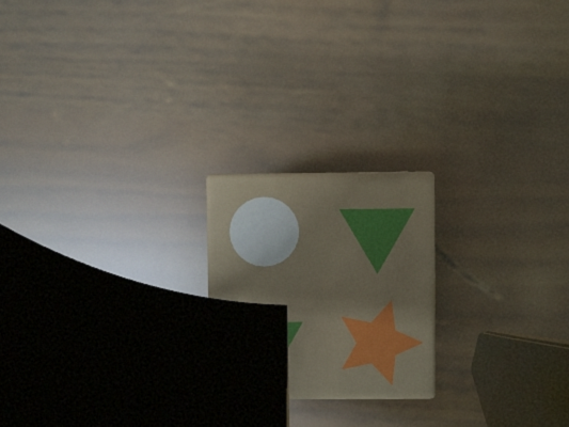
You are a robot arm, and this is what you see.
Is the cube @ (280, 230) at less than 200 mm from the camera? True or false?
True
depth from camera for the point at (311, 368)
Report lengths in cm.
13.3
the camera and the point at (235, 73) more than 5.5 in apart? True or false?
True
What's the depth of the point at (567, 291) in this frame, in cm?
17.8
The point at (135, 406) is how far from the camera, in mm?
20
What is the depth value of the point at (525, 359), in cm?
10.2
